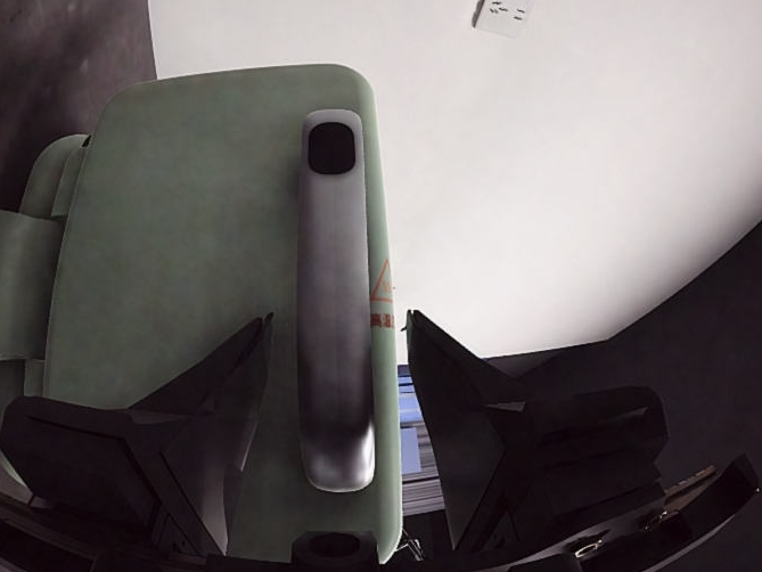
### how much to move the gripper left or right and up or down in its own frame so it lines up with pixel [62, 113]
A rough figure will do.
24cm left, 8cm up

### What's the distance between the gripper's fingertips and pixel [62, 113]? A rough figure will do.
31cm

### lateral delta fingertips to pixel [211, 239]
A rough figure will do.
5cm left

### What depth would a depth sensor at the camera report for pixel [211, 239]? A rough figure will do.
16cm

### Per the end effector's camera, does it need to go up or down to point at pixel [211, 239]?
Up

